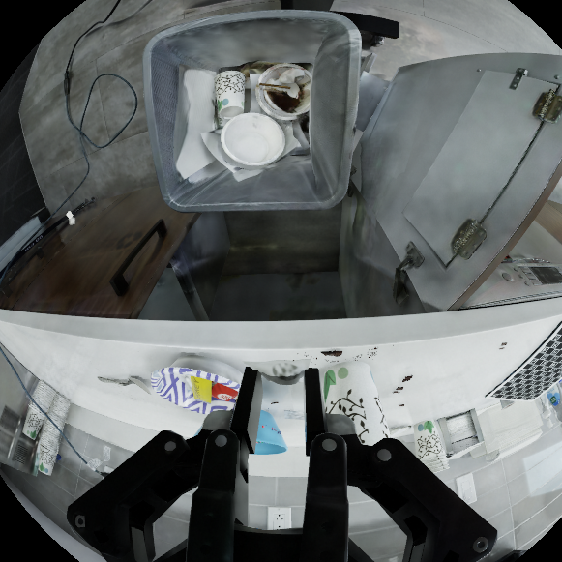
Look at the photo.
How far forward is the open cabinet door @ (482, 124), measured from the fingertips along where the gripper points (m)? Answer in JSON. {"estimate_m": 0.227}
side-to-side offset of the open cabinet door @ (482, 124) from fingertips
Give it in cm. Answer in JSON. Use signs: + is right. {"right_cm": 28.7}
